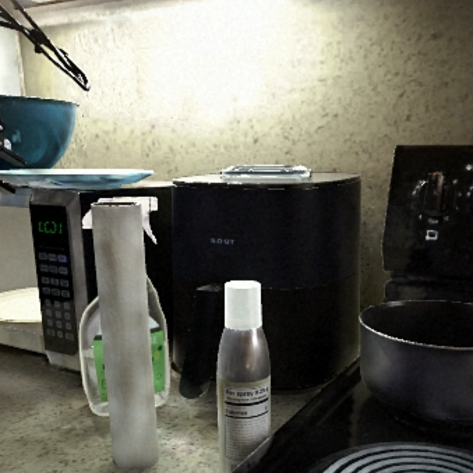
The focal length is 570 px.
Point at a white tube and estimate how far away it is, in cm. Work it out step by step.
Position in the image: (131, 300)
Endpoints: (115, 202), (134, 469)
Size in the image = sqrt((134 - 115)^2 + (469 - 202)^2) = 268 px
Actual size ≈ 28.2 cm
Distance = focal length * actual size / size in the image = 570 * 28.2 / 268 = 60.0 cm
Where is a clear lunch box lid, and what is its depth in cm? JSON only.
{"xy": [282, 173], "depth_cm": 77.8}
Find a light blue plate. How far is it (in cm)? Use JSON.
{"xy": [108, 176], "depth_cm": 76.9}
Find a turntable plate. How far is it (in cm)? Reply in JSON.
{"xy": [6, 304], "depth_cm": 105.9}
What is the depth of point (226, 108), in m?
1.025
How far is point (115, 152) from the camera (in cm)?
116.1
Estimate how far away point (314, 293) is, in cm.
76.3
